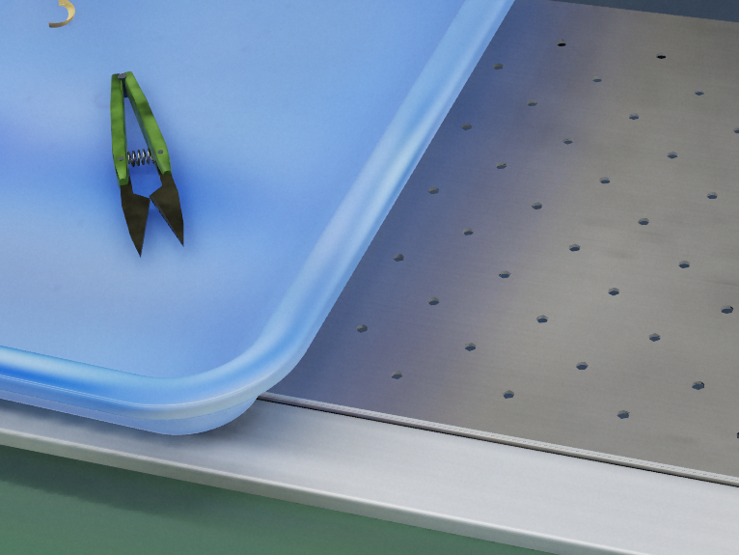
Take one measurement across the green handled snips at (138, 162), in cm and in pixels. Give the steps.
True span: about 2.1 cm
Edges: (114, 168), (169, 155)
Span in pixels = sqrt((169 - 114)^2 + (168 - 155)^2) = 57 px
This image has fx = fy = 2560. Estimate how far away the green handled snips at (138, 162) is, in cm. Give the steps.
Depth = focal length * true span / span in pixels = 2560 * 2.1 / 57 = 94.3 cm
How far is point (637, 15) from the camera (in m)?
1.01
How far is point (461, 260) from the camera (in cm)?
92.2
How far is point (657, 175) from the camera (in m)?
0.94
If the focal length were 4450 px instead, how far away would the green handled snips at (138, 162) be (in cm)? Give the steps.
Depth = focal length * true span / span in pixels = 4450 * 2.1 / 57 = 163.9 cm
